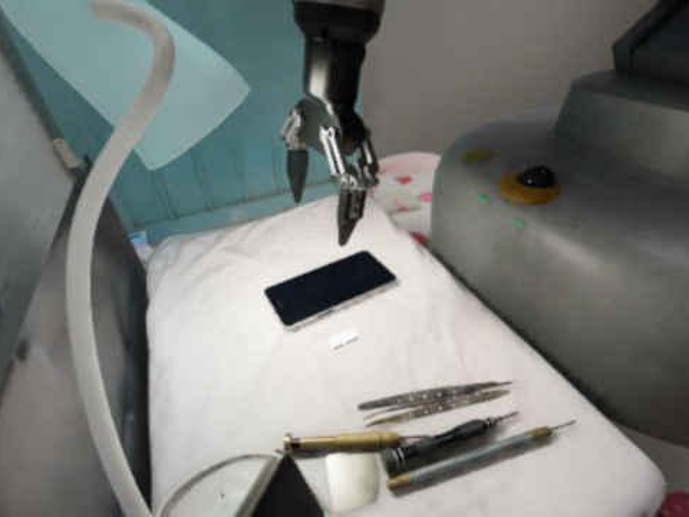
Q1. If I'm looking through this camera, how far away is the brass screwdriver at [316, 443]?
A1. About 284 millimeters.

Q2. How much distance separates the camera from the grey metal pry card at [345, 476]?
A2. About 272 millimeters.

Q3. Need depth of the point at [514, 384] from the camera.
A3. About 326 millimeters.

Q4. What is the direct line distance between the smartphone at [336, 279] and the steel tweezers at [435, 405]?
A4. About 192 millimeters.

